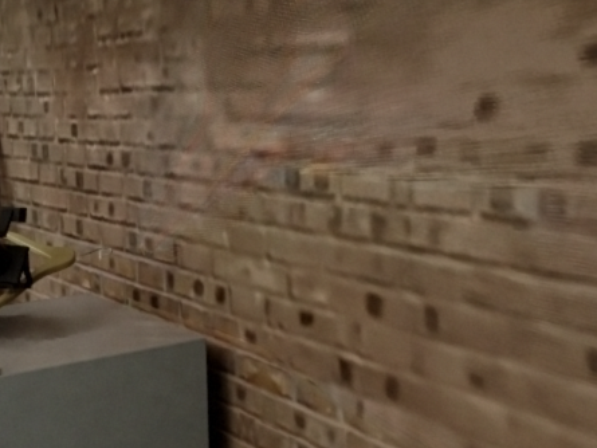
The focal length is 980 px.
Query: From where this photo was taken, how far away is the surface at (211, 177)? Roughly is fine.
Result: 185 cm
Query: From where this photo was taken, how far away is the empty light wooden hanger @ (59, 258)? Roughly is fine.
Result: 175 cm
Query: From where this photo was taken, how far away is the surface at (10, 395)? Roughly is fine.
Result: 155 cm
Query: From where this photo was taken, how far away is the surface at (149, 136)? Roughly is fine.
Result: 203 cm
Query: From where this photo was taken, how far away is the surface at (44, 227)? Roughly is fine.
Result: 253 cm
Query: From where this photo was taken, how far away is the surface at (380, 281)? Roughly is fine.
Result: 149 cm
